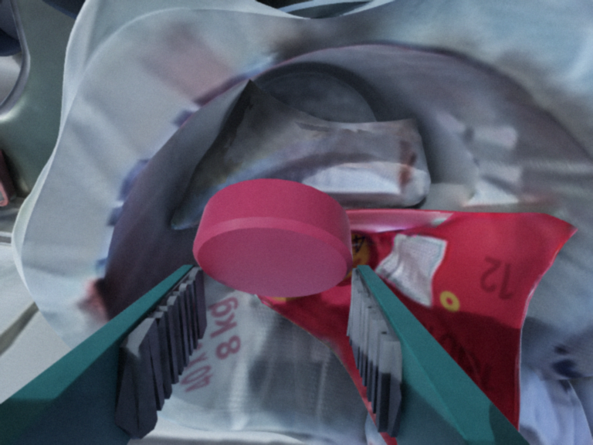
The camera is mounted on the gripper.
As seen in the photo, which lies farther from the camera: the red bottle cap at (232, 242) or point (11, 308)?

point (11, 308)

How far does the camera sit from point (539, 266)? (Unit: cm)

about 11.3 centimetres

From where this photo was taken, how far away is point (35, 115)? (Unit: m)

about 0.265 metres

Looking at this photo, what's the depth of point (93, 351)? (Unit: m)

about 0.054 metres

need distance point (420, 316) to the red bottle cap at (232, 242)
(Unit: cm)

about 14.0 centimetres

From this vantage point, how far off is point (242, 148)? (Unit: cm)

about 15.4 centimetres

